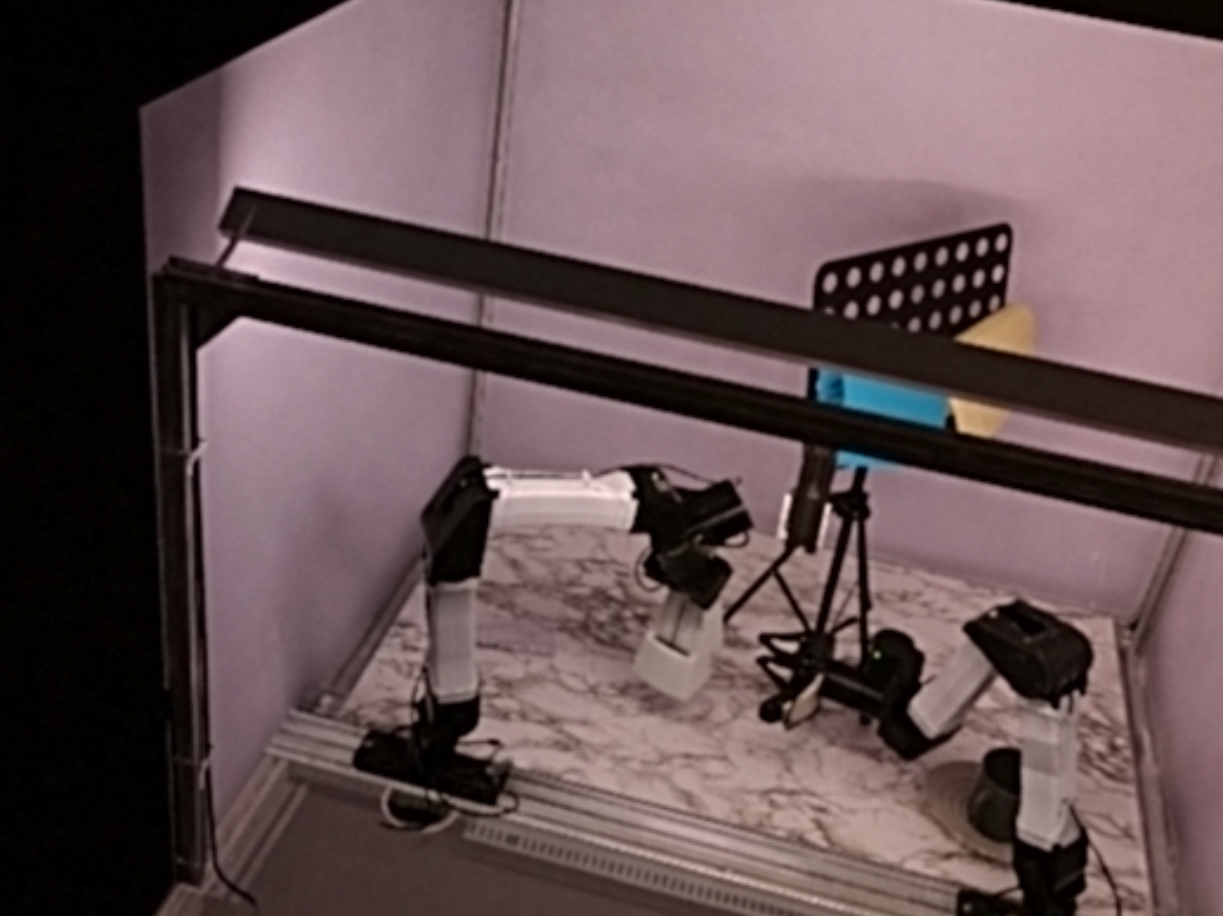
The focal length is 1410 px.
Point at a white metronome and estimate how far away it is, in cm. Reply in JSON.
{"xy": [688, 659], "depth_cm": 192.2}
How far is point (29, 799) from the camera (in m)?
2.737
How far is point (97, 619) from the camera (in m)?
3.214
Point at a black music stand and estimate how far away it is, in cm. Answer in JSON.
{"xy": [841, 296], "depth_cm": 177.4}
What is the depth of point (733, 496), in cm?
173.3
